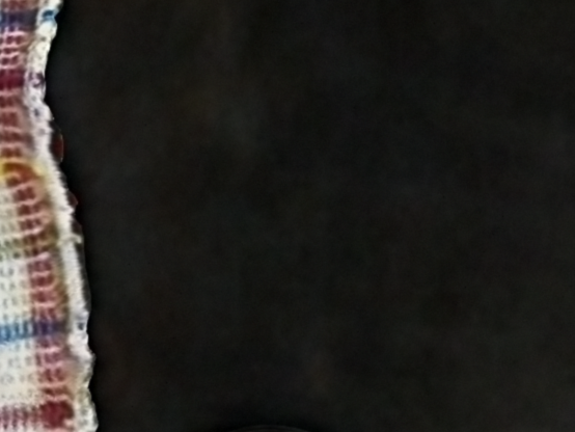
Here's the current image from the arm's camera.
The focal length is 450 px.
the spot at 195,294 depth from viewpoint ... 15.6 cm.
nearest pick (the spot at 537,26, the spot at 340,421) ... The spot at 340,421.
the spot at 197,263 depth from viewpoint ... 15.8 cm.
camera-to-spot at 431,139 distance ... 17.2 cm.
range to the spot at 568,47 ... 18.2 cm.
estimated depth of the spot at 81,33 ... 16.9 cm.
